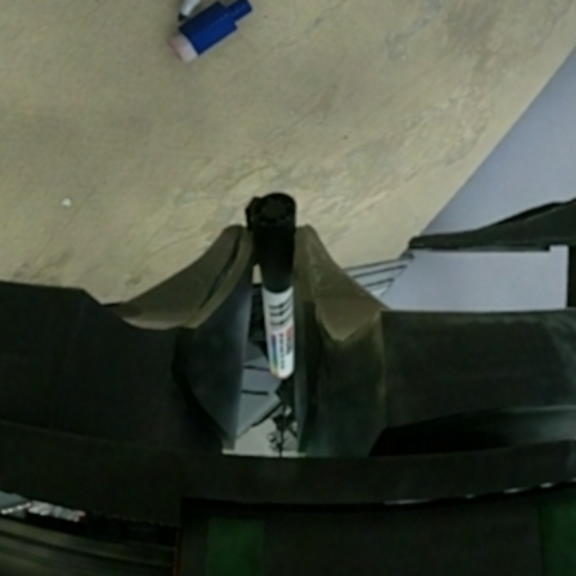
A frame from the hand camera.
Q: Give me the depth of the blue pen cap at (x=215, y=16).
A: ~19.4 cm
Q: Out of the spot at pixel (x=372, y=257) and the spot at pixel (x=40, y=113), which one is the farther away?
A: the spot at pixel (x=372, y=257)
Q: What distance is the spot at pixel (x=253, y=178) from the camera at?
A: ~33.2 cm
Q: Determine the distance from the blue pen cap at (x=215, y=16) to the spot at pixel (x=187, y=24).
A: ~1.3 cm
